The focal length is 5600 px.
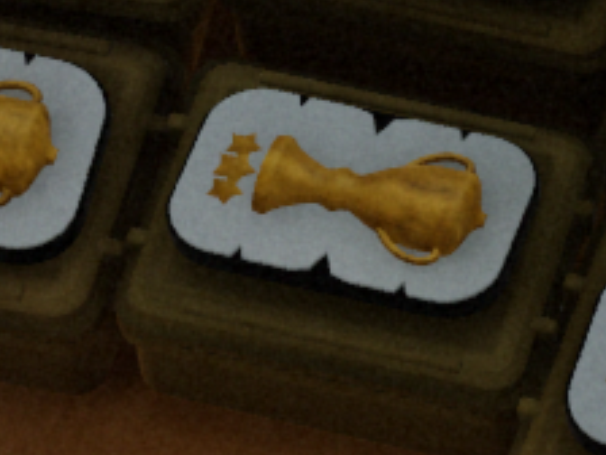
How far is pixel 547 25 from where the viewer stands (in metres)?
1.233

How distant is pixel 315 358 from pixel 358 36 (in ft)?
0.274

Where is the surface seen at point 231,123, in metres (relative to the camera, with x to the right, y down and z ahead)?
(-0.016, -0.023, 1.224)

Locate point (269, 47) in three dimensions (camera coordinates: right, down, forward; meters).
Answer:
(-0.008, -0.041, 1.269)

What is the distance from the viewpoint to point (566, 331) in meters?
1.200

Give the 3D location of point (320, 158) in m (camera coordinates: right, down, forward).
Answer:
(0.004, -0.015, 1.217)

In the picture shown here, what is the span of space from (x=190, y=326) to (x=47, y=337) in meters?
0.032

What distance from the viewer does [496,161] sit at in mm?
1213

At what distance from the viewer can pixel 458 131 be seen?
1.219m

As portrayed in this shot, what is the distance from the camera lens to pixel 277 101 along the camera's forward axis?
1.227 metres

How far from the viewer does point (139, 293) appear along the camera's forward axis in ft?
3.974

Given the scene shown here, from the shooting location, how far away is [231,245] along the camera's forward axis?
3.952 ft

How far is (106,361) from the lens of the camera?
1.242 meters

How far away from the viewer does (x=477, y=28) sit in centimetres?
123.6

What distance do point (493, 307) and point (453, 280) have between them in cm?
1.2
